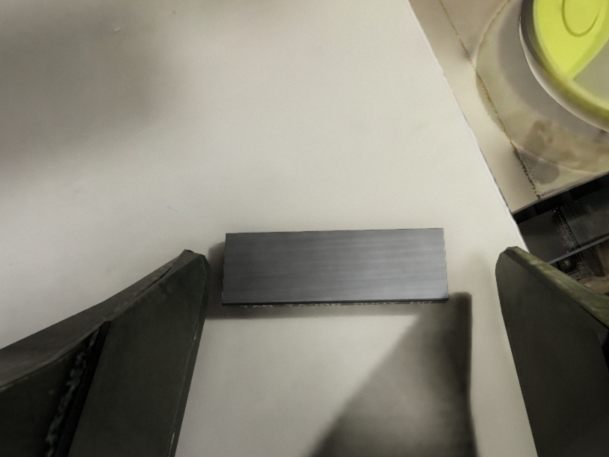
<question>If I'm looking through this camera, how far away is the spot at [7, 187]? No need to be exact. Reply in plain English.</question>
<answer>The camera is 18 cm from the spot at [7, 187].</answer>
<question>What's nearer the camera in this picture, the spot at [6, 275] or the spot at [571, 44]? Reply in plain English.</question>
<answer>Closer: the spot at [6, 275]</answer>
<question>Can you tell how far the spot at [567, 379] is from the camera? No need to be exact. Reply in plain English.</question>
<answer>The depth is 10 cm.</answer>
